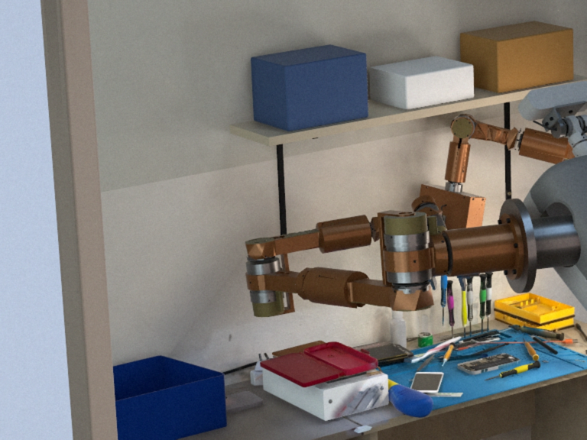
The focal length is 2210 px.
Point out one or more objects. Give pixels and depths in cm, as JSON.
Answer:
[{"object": "storage box", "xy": [533, 53], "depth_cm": 458.0}, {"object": "yellow tool case", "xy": [535, 309], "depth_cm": 481.6}, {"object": "open silver phone", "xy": [476, 365], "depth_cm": 453.2}, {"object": "open red case", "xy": [313, 369], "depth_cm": 428.3}, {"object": "grey phone", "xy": [239, 404], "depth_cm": 436.6}]

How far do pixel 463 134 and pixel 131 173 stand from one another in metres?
0.73

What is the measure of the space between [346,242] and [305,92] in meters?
0.33

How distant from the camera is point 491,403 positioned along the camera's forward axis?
4.87 metres

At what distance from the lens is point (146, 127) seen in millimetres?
4287

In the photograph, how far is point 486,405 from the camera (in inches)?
191.31

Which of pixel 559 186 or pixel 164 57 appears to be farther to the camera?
pixel 164 57

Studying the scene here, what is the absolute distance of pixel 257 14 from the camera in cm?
437.0

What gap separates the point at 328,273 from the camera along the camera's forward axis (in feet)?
13.11

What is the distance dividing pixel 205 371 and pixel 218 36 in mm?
655

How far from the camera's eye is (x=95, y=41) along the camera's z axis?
13.747ft

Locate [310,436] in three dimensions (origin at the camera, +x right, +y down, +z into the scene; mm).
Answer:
(33, 411, 4204)

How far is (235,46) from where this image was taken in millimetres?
4357

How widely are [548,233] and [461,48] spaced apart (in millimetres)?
873

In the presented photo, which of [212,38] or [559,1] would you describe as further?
[559,1]

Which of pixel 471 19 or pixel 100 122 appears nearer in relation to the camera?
pixel 100 122

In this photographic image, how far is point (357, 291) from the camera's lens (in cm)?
393.9

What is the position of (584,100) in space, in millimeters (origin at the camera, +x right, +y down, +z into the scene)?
(537, -221, 4089)
